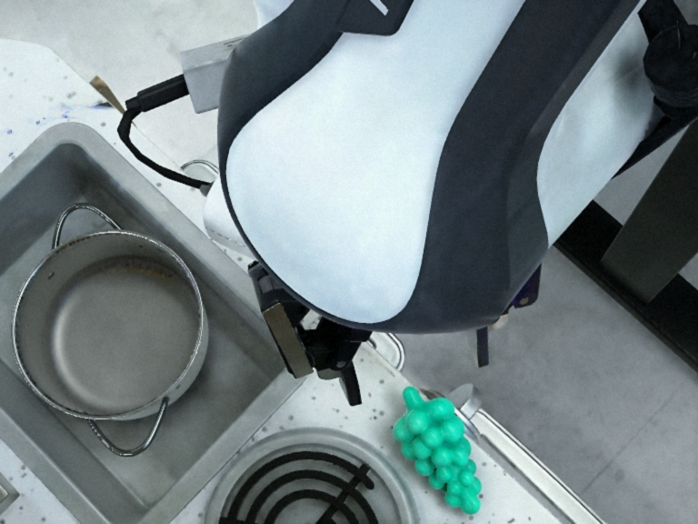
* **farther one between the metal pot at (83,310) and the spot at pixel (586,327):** spot at pixel (586,327)
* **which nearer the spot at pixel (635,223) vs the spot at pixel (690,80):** spot at pixel (690,80)
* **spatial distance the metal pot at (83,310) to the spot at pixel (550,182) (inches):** 22.5
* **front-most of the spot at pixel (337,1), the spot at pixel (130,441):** spot at pixel (337,1)
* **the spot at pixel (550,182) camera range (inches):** 10.1
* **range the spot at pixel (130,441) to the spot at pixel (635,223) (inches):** 21.5
